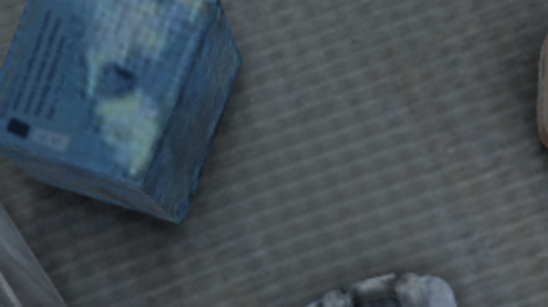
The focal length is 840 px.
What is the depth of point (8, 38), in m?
0.397
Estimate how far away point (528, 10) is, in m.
0.382
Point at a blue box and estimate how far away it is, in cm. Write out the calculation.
Location: (135, 52)
Opposite edges: (9, 45), (219, 123)
Size in pixels = √((219 − 9)² + (123 − 45)²) = 224 px
True size ≈ 9.0 cm
Depth = focal length × true size / size in pixels = 840 × 9.0 / 224 = 33.8 cm
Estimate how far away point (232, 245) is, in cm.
36.8
